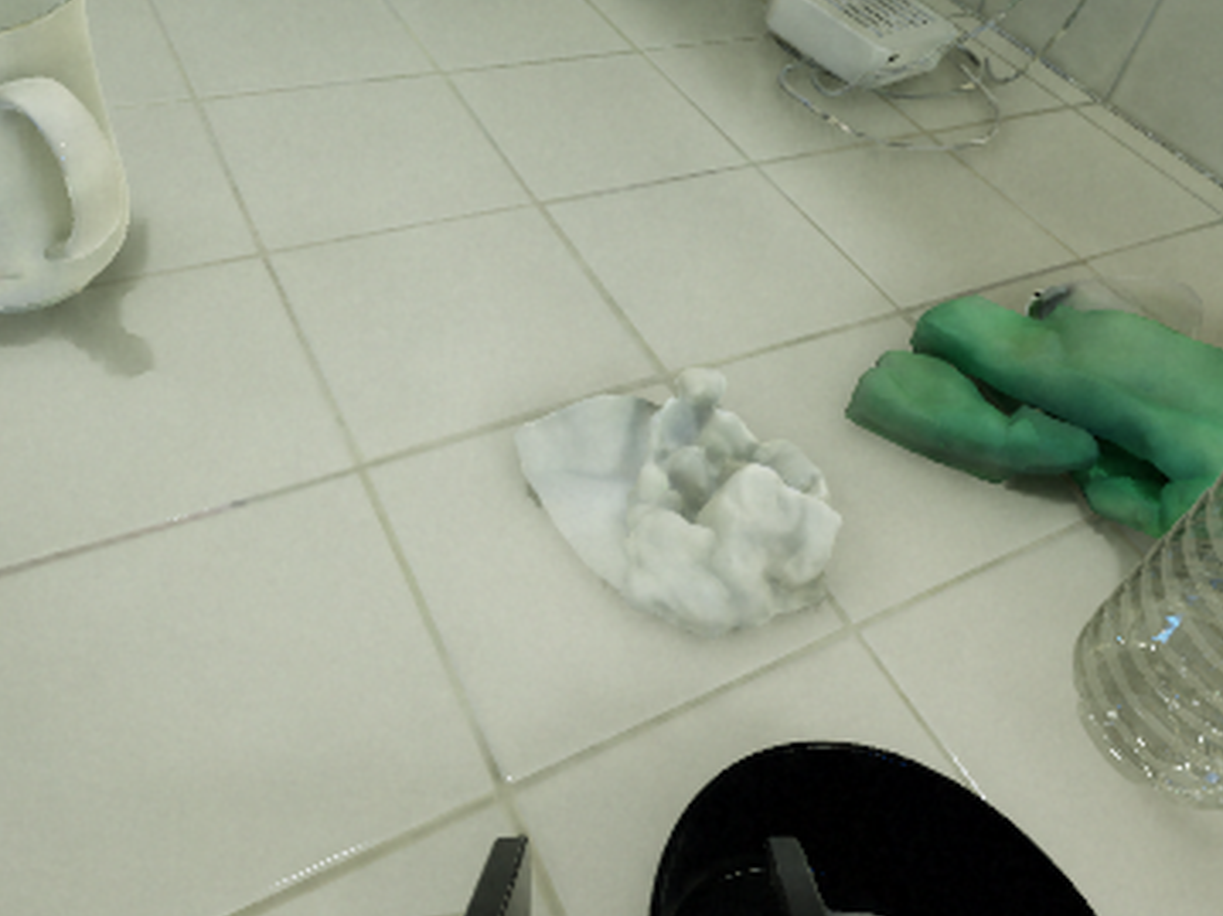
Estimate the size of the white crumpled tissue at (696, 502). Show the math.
True span: about 7.6 cm
Edge pixels: (575, 548), (810, 460)
Span in the image = sqrt((810 - 575)^2 + (548 - 460)^2) = 251 px
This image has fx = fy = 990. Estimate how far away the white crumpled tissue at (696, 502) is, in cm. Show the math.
Distance from the camera = focal length * true span / span in the image = 990 * 7.6 / 251 = 30.0 cm
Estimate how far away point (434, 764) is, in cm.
24.3
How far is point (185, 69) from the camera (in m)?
0.441
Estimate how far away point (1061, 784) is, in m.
0.266
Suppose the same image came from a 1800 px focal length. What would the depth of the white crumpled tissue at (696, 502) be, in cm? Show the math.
Distance from the camera = focal length * true span / span in the image = 1800 * 7.6 / 251 = 54.5 cm
